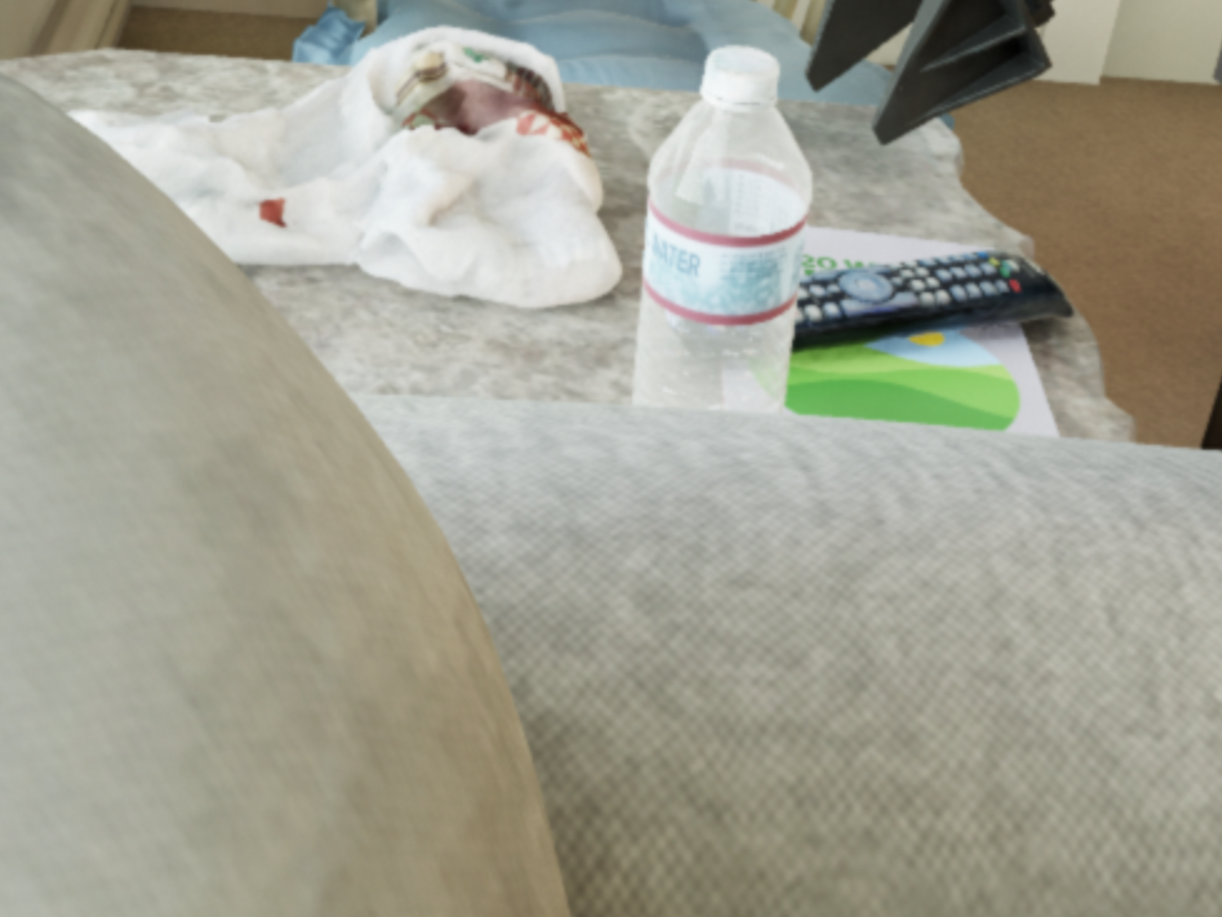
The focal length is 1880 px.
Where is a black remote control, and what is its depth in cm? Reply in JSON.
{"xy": [890, 316], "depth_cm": 89.7}
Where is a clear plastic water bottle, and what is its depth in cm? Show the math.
Pixel: (715, 243)
Edge pixels: (644, 249), (801, 261)
Size in pixels = sqrt((801 - 644)**2 + (261 - 249)**2) = 157 px
True size ~ 6.2 cm
Depth = focal length * true size / size in pixels = 1880 * 6.2 / 157 = 74.2 cm
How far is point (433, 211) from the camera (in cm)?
93.7
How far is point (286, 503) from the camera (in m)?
0.345
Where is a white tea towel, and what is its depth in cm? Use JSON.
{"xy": [438, 163], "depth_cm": 96.0}
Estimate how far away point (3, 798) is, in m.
0.259
